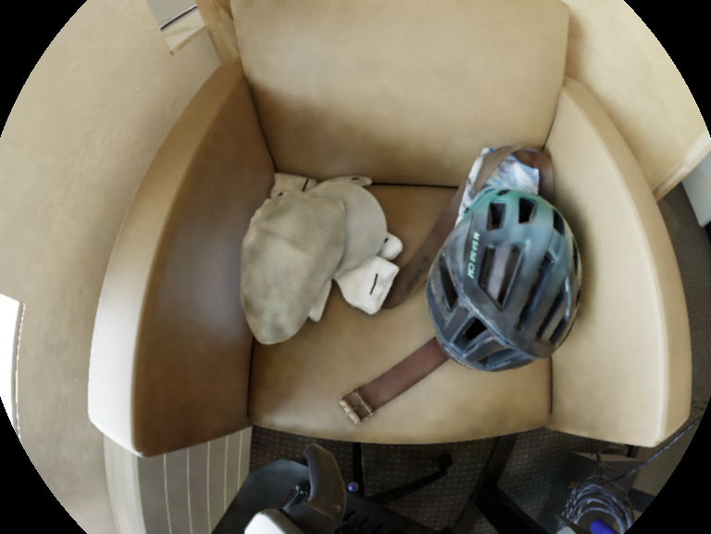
please estimate depth for the belt @ column 405, row 380
Use a full sentence.
Answer:
The camera is separated from the belt @ column 405, row 380 by 349 mm.
Give the depth of the grey cap @ column 293, row 235 relative to the camera. Use a full sentence.
Answer:
Along the camera's viewing axis, the grey cap @ column 293, row 235 is 339 mm out.
Is it the bicycle helmet @ column 561, row 272 or the surface at column 298, row 164 that's closer to the camera? Use a full sentence.
Answer:
Between the bicycle helmet @ column 561, row 272 and the surface at column 298, row 164, the lens is nearest to the bicycle helmet @ column 561, row 272.
Tell me how far it is between the surface at column 429, row 446 and the grey cap @ column 293, row 235. Use a full sentence.
Answer:
The straight-line distance between the surface at column 429, row 446 and the grey cap @ column 293, row 235 is 800 mm.
Is it more than 100 mm from the camera to the surface at column 98, row 350? Reply YES or NO.
Answer:
YES
Would you say the surface at column 511, row 330 sits under 400 mm away from the camera? Reply YES or NO.
Answer:
YES
